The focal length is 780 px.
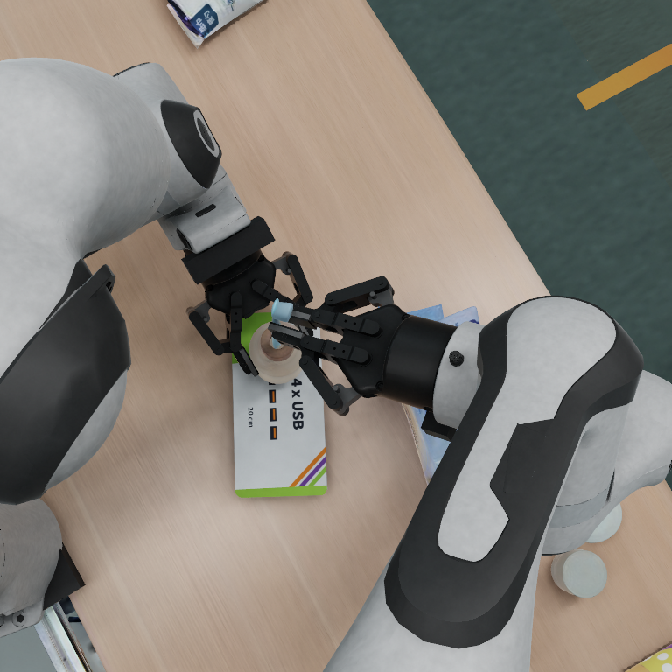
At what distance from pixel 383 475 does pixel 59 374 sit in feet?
2.19

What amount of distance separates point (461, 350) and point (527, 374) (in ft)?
0.53

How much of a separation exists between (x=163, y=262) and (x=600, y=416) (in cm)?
66.8

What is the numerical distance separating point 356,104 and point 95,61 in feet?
1.16

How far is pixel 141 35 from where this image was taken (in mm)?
1048

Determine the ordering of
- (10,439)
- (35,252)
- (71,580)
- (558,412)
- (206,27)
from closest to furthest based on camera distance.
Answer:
1. (10,439)
2. (35,252)
3. (558,412)
4. (71,580)
5. (206,27)

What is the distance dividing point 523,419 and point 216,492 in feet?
1.93

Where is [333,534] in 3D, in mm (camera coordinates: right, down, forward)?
(-3, 239, 934)

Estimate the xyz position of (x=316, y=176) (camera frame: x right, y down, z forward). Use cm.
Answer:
(-2.6, -21.1, 102.4)

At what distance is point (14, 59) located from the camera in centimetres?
38.0

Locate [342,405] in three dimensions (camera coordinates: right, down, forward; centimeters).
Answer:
(0.6, 5.9, 66.2)

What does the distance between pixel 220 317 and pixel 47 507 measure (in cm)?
30.3

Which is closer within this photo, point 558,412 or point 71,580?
point 558,412

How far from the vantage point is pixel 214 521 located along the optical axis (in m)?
0.93

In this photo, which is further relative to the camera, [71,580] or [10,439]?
[71,580]

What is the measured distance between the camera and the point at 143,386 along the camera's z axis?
37.57 inches

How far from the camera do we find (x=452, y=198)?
1.03m

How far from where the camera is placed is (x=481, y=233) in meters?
1.02

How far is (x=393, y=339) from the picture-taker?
634 mm

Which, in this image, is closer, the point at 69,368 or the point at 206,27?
the point at 69,368

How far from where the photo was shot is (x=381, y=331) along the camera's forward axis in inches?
26.21

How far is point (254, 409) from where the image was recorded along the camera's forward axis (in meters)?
0.93

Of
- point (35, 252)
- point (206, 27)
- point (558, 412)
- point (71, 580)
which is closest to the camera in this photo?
point (35, 252)
